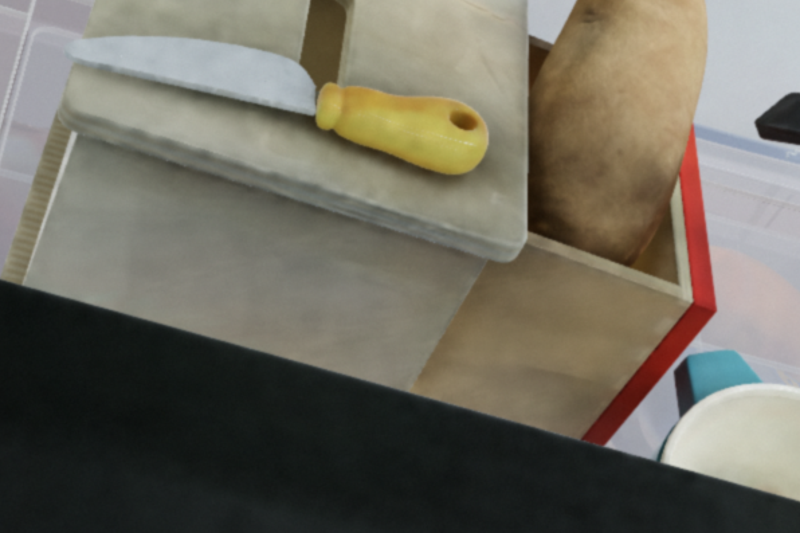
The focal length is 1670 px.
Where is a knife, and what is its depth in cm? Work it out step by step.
Position in the image: (430, 144)
Opposite edges: (102, 37), (487, 147)
Size in pixels = sqrt((487 - 102)^2 + (147 - 37)^2) = 400 px
Actual size: about 12.2 cm
Depth = focal length * actual size / size in pixels = 1670 * 12.2 / 400 = 50.9 cm
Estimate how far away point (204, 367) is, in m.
0.27
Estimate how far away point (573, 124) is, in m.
0.56
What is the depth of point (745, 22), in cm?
149.3
